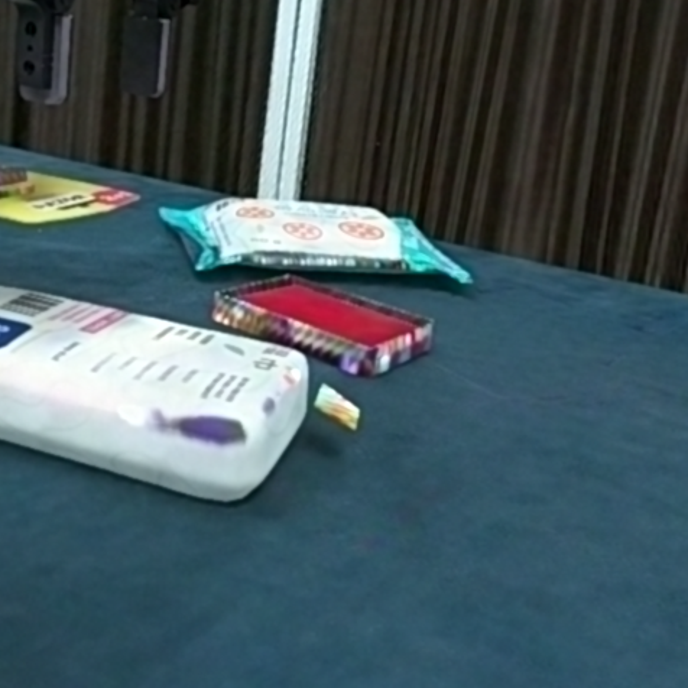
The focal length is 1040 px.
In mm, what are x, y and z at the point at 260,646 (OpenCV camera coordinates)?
(-27, 96, 344)

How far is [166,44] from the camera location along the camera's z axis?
1.599ft

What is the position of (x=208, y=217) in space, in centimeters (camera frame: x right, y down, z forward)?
(-11.0, -10.3, 83.1)

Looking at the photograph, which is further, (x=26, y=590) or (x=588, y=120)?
(x=588, y=120)

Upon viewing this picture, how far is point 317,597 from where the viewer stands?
14.79 inches

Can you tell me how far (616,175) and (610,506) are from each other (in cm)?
55.7

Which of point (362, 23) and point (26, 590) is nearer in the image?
point (26, 590)

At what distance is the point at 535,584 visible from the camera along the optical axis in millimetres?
406

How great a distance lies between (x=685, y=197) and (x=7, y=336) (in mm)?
669

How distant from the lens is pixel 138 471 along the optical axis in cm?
43.1

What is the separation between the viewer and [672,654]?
376mm

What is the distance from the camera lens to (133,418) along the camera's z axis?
42.2cm

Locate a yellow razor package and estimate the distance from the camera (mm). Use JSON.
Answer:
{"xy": [10, 198], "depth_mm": 488}

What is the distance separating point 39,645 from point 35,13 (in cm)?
24.7

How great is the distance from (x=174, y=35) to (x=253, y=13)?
97 millimetres

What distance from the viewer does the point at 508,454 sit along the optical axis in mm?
517

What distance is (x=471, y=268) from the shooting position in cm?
87.4

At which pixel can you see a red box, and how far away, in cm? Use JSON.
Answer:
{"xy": [354, 347], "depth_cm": 59.0}
